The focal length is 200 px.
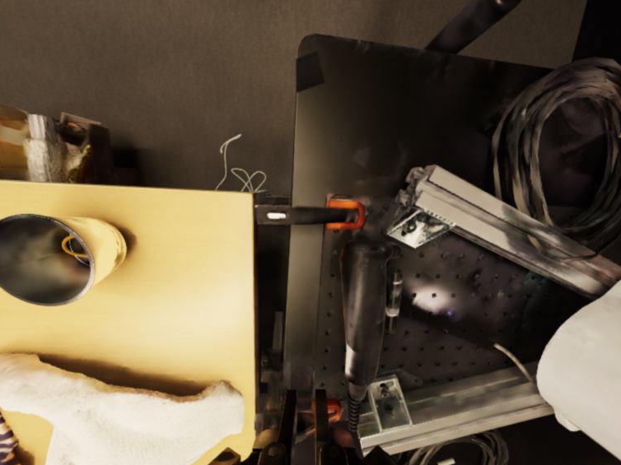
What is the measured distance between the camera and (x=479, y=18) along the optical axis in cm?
17.9

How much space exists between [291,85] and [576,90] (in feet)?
2.831

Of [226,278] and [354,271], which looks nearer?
[354,271]

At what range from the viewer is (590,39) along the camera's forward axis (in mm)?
876

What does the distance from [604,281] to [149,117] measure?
1.260m

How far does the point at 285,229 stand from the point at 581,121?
87.0cm

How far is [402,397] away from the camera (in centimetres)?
24.8

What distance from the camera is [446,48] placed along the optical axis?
21.6 cm

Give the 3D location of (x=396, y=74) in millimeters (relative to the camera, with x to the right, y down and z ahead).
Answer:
(85, -156, 203)

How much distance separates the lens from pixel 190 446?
252 millimetres

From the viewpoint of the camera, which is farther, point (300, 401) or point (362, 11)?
point (362, 11)

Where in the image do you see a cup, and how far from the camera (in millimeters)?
(48,283), 190 millimeters

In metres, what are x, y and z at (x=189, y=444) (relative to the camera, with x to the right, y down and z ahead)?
(-0.150, 0.262, 0.250)

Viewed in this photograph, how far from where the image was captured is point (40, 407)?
200mm

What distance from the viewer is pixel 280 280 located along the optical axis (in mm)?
1035

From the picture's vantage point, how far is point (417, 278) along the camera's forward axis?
0.789 feet

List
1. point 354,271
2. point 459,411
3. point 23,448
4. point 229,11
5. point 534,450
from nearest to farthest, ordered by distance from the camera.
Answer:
point 354,271 → point 459,411 → point 23,448 → point 534,450 → point 229,11

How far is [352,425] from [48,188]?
16.85 inches
